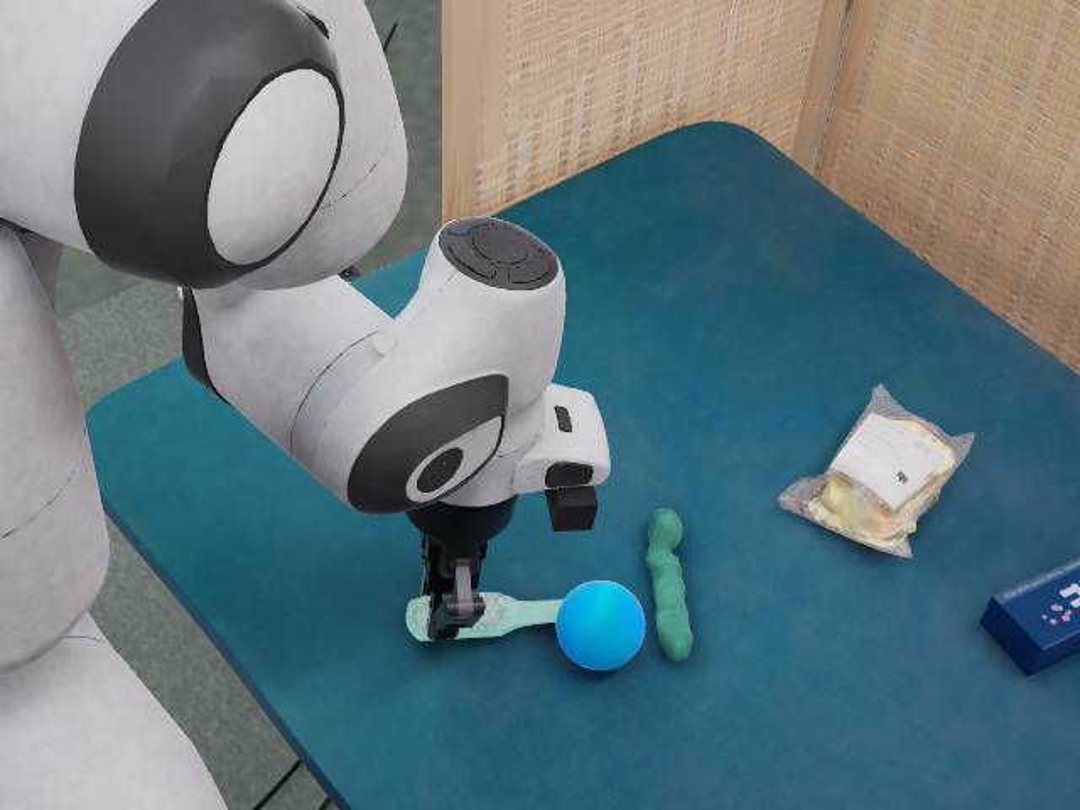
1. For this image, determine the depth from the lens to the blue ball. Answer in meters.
1.135
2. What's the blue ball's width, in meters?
0.061
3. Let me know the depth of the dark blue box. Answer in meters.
1.182
